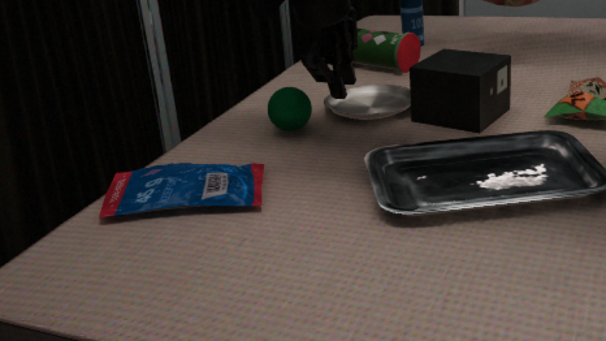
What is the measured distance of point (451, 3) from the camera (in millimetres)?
1746

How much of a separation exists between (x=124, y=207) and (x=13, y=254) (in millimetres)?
266

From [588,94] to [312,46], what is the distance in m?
0.385

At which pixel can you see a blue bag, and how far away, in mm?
(125,185), 935 mm

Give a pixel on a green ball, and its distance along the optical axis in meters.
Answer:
(286, 117), 1.063 meters

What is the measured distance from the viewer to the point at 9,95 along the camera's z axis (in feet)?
3.355

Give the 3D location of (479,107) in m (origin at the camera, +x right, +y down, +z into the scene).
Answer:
(0.237, -0.085, 1.010)

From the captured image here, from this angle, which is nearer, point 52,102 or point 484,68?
point 484,68

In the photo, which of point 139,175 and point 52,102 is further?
point 52,102

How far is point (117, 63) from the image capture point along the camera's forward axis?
123.0 centimetres

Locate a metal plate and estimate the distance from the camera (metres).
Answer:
(368, 108), 1.153 metres

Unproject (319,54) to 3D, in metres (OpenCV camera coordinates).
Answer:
(0.022, -0.154, 0.999)

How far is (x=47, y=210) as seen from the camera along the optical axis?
110.9cm

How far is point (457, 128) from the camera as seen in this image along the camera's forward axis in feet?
3.427

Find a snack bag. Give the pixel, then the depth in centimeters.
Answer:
(578, 107), 101.0 centimeters

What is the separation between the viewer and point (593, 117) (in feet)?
3.311

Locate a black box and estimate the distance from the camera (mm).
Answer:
[487, 82], 1015 mm

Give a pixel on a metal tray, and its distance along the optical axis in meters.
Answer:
[428, 173], 0.915 meters

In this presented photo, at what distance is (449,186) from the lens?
2.877 feet

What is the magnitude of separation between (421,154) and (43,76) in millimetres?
543

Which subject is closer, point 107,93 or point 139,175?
point 139,175

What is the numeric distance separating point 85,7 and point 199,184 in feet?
1.377

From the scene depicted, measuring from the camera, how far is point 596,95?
1.062 metres
